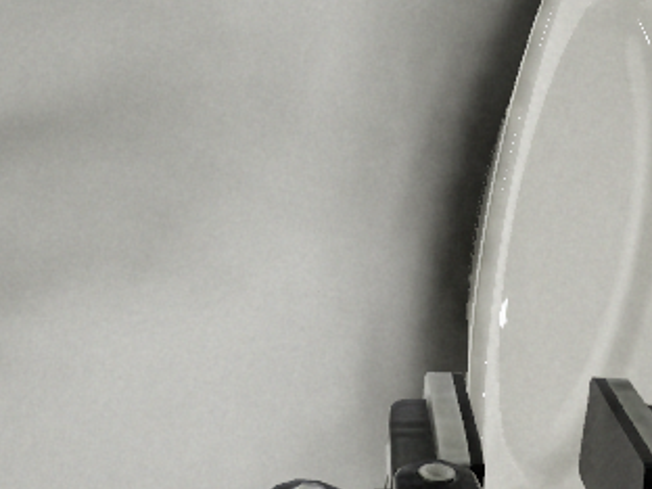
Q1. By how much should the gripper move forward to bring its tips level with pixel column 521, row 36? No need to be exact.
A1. 0.12 m

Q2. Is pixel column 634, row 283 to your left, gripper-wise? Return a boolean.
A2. False

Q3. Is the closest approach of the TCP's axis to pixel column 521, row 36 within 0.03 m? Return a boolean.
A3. False

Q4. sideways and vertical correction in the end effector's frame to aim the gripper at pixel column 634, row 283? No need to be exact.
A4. Right by 0.09 m and down by 0.04 m

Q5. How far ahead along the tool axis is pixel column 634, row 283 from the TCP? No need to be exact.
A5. 0.21 m

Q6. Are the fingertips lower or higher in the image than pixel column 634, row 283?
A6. Lower

